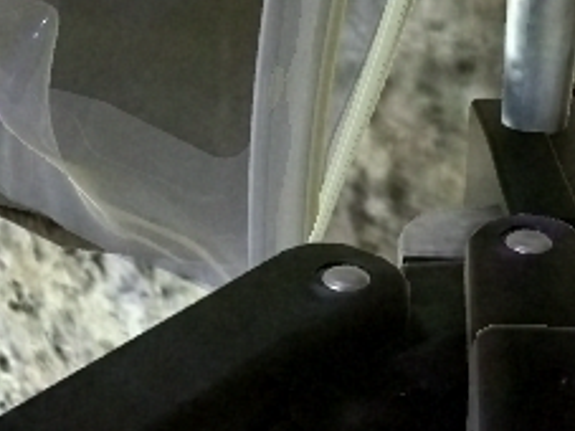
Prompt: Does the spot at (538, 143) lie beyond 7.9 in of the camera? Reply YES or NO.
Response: NO

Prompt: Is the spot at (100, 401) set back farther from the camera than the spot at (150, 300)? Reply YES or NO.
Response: NO

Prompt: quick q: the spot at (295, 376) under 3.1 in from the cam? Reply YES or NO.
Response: NO

